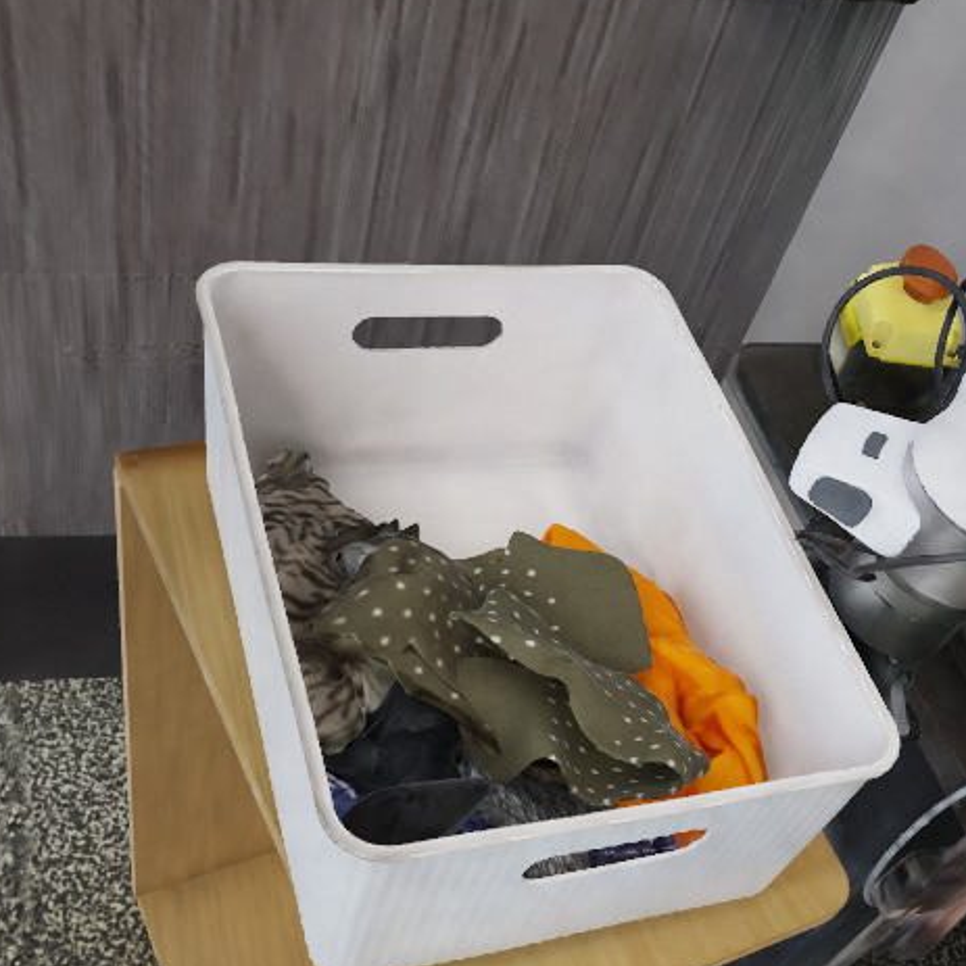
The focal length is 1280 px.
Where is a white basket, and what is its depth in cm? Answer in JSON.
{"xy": [460, 430], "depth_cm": 88.5}
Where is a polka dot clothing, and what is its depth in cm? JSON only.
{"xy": [601, 735], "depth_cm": 65.1}
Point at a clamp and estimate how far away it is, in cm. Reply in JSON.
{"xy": [931, 877], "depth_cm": 75.8}
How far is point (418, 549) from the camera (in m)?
0.703
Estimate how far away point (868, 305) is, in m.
0.903
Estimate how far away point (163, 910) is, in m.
1.328
